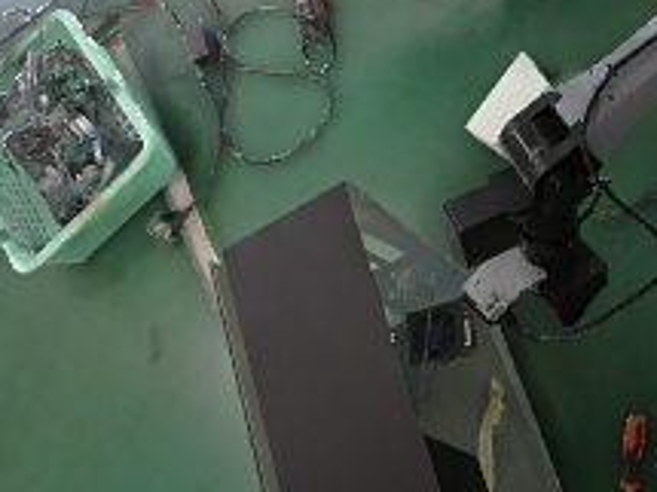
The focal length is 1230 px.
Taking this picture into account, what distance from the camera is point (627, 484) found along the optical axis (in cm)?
136.5

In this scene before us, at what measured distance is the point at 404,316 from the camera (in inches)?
62.41

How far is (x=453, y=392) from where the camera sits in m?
1.54

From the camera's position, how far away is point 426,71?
1740mm

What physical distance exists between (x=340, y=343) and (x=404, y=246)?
242 mm

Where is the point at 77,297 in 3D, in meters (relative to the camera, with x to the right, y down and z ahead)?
(-0.382, 0.079, 1.951)

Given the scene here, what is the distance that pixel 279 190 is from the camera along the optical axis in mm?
1809

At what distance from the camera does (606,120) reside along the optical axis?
1049mm

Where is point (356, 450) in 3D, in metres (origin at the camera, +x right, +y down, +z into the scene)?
(0.027, 0.195, 1.180)

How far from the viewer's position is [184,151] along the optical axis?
6.356 feet

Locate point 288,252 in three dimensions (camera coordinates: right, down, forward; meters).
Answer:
(-0.040, 0.006, 1.304)

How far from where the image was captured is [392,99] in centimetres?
175.5

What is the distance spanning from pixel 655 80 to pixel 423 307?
1.976 ft

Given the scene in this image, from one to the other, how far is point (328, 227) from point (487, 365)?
35.3 centimetres

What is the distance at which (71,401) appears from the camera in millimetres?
1884
